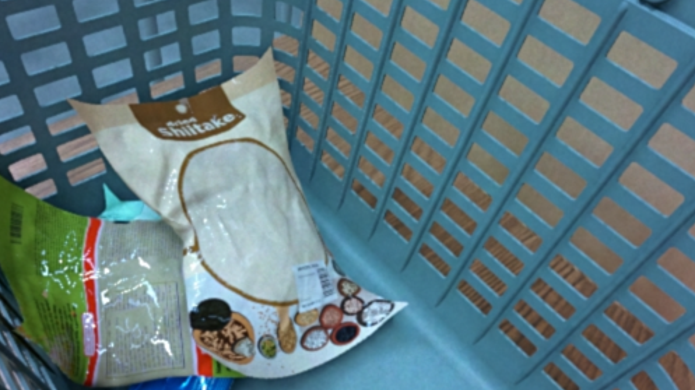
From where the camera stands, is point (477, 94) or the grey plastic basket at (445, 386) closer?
In the comparison between point (477, 94) and the grey plastic basket at (445, 386), the closer to the camera is point (477, 94).
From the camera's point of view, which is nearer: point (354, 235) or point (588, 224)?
Measured from the camera, the closer of point (354, 235) and point (588, 224) is point (588, 224).
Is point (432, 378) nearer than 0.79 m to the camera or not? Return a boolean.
True
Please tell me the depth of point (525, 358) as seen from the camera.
From where the picture was taken, point (525, 358) is about 0.350 m away.
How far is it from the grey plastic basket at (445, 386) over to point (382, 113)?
Straight-line distance, the grey plastic basket at (445, 386) to point (382, 113): 0.285 m.
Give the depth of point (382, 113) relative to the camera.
Relative to the camera, point (382, 113) sits at a depth of 0.559 m.
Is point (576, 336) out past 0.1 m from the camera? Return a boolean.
True
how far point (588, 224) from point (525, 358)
In the real scene, point (588, 224) and point (525, 358) are separated by 0.113 m, point to point.
